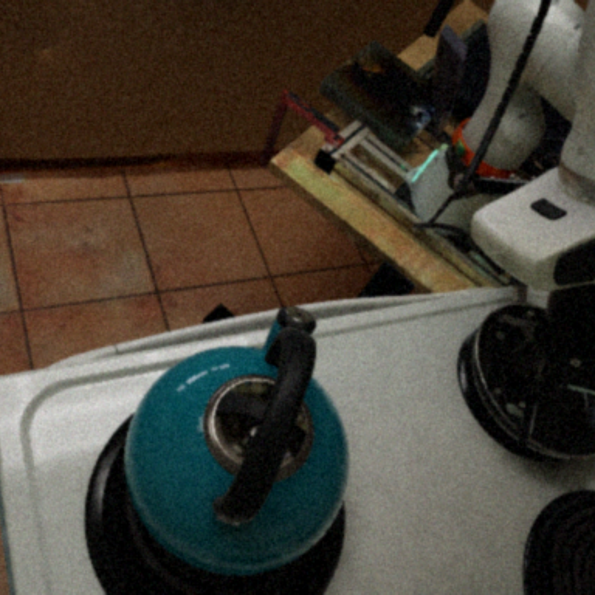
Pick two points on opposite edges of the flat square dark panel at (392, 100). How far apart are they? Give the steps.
True size ≈ 20.3 cm
Endpoints: (343, 63), (425, 125)
Size in pixels = sqrt((425 - 343)^2 + (125 - 63)^2) = 103 px
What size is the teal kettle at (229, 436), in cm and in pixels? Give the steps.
True size ≈ 18.9 cm
Endpoints: (206, 350), (267, 570)
Size in pixels = sqrt((267 - 206)^2 + (570 - 350)^2) = 228 px
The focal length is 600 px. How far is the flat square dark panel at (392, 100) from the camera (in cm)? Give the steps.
Distance from the camera = focal length * true size / size in pixels = 600 * 20.3 / 103 = 118.3 cm
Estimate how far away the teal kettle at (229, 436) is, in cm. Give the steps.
Distance from the camera = focal length * true size / size in pixels = 600 * 18.9 / 228 = 49.7 cm
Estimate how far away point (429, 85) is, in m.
1.243
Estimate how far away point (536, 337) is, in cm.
39.9
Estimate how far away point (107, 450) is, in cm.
56.4
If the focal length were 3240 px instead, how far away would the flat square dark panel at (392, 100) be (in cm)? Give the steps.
Distance from the camera = focal length * true size / size in pixels = 3240 * 20.3 / 103 = 638.6 cm
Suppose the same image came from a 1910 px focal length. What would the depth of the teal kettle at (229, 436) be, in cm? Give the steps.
Distance from the camera = focal length * true size / size in pixels = 1910 * 18.9 / 228 = 158.3 cm
